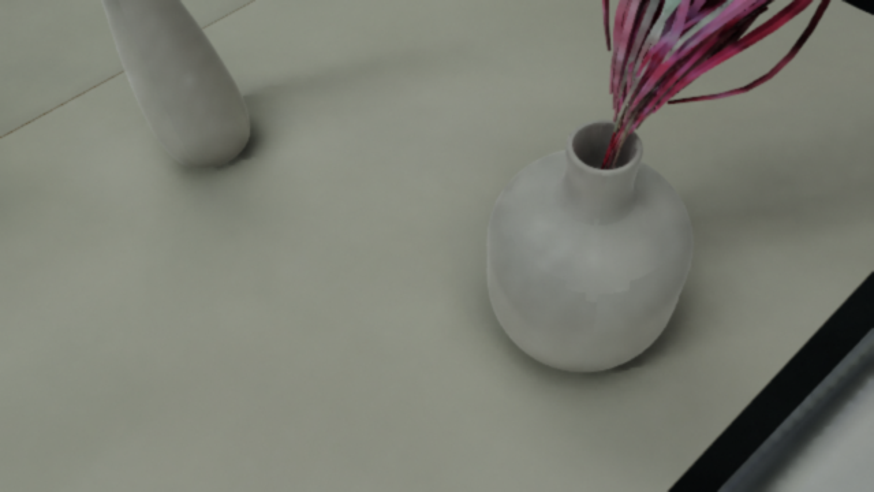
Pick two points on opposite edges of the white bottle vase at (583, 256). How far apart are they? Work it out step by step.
True size ≈ 8.1 cm
Edges: (497, 316), (677, 193)
Apparent size = sqrt((677 - 497)^2 + (316 - 193)^2) = 218 px
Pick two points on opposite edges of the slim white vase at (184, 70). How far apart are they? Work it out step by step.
True size ≈ 4.3 cm
Edges: (135, 95), (218, 54)
Apparent size = sqrt((218 - 135)^2 + (95 - 54)^2) = 93 px
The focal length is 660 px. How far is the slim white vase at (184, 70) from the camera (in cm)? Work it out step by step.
Depth = focal length * true size / apparent size = 660 * 4.3 / 93 = 30.5 cm
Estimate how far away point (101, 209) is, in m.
0.341
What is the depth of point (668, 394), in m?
0.263
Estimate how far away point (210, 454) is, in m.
0.264
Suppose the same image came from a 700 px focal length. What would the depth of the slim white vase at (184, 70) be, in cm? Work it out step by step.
Depth = focal length * true size / apparent size = 700 * 4.3 / 93 = 32.4 cm
